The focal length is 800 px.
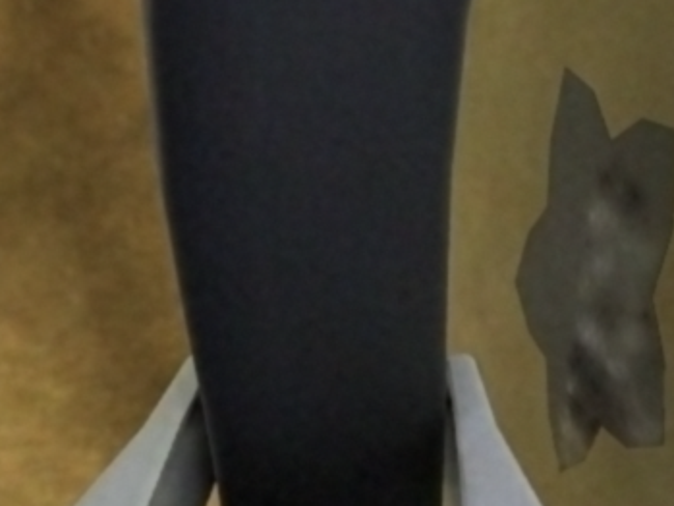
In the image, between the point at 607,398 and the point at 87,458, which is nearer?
the point at 607,398

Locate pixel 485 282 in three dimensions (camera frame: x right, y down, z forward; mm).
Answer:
(44, 9, 230)

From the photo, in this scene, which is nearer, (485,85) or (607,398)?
(607,398)

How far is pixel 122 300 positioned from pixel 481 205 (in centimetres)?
12.6

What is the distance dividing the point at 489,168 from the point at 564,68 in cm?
5.1

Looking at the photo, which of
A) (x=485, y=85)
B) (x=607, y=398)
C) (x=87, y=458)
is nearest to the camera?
(x=607, y=398)

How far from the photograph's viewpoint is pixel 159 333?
284 mm

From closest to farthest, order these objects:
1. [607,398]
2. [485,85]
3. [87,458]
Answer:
[607,398] < [485,85] < [87,458]

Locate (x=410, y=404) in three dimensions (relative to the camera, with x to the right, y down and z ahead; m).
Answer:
(0.010, 0.020, 0.107)

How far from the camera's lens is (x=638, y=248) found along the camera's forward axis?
152 millimetres

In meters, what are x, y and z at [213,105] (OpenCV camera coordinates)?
(-0.012, -0.014, 0.077)

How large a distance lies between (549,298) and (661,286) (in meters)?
0.046

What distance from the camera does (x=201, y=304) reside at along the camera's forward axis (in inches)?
3.64

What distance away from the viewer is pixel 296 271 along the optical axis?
0.090 metres

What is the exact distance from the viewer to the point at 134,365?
0.287m

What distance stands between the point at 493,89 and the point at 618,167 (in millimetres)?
57

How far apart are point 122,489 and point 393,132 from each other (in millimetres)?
56

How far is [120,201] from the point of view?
0.258m

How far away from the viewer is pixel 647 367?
157mm

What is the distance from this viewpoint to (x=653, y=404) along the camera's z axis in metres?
0.157

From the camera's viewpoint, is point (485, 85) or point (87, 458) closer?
point (485, 85)

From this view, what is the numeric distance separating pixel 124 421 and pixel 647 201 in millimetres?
213

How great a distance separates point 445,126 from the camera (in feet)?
0.286
